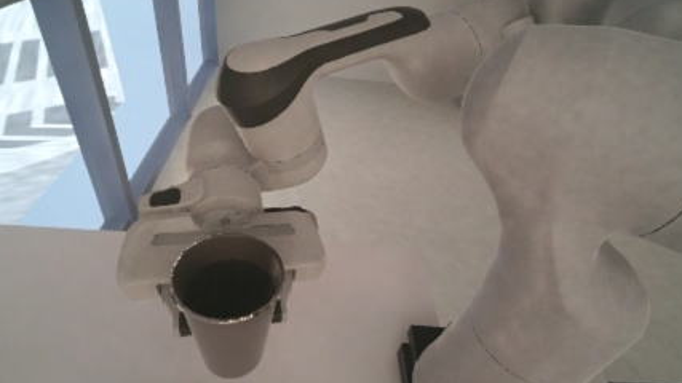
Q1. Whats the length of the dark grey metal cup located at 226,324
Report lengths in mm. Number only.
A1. 122

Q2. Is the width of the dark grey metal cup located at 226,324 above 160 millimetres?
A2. no

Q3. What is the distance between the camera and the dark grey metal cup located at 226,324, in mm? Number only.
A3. 276

